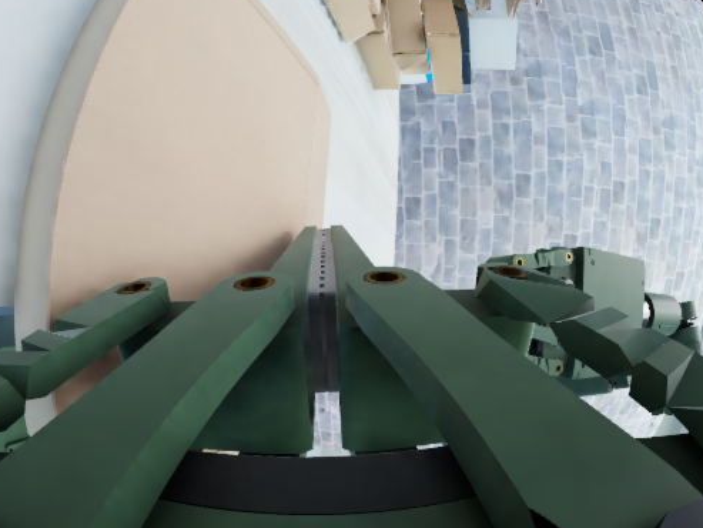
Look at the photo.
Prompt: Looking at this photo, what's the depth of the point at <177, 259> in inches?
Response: Around 2.7 inches

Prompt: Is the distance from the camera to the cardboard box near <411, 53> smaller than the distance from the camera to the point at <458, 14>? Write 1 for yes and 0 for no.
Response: 1

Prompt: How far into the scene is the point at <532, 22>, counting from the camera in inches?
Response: Around 27.8 inches

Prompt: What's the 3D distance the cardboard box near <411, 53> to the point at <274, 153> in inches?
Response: Around 12.5 inches

